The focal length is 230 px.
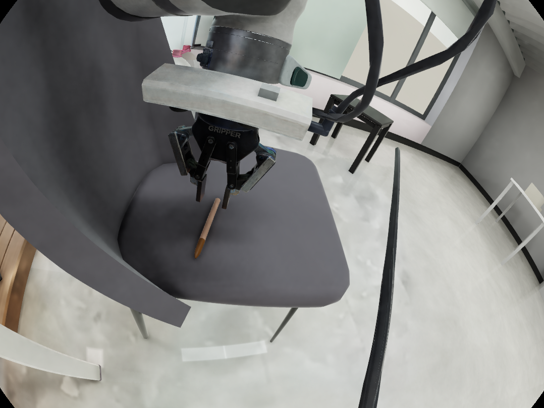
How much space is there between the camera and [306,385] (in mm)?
582

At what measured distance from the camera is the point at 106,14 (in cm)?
15.6

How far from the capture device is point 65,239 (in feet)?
0.37

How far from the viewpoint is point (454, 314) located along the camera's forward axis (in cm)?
94.0

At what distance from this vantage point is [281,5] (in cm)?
12.6

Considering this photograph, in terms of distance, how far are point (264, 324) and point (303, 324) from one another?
14.9 cm

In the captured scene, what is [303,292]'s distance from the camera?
325 mm

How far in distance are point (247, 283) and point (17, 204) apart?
0.942 feet

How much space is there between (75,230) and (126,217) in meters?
0.23

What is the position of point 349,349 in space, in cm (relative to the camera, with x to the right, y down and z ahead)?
(29.8, 56.0, 71.1)

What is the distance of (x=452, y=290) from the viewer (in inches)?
42.47

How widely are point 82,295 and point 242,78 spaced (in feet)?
2.82

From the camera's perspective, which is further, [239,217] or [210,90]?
[239,217]

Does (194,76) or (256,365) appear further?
(256,365)

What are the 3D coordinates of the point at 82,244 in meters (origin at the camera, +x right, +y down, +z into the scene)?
(-0.141, 0.030, 0.124)

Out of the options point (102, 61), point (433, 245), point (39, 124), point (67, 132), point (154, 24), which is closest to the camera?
point (39, 124)

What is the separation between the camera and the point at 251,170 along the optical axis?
0.985ft
